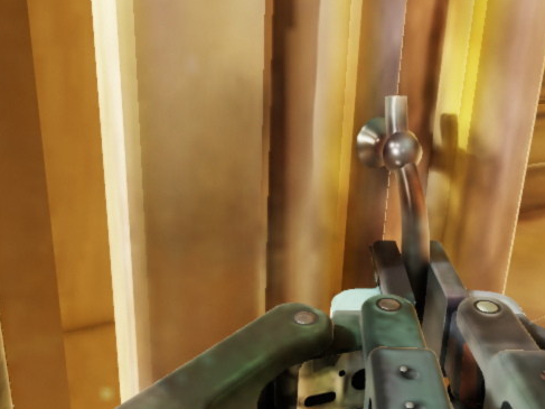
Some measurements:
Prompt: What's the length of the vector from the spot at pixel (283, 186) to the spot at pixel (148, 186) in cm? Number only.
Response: 4

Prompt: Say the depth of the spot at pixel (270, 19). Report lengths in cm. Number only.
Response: 13

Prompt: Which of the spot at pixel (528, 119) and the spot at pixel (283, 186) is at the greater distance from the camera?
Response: spot at pixel (528, 119)

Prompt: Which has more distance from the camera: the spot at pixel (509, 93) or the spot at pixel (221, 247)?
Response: spot at pixel (509, 93)

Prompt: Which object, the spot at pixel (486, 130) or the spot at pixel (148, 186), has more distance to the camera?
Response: spot at pixel (486, 130)

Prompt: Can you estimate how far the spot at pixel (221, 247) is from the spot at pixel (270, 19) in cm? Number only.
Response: 6

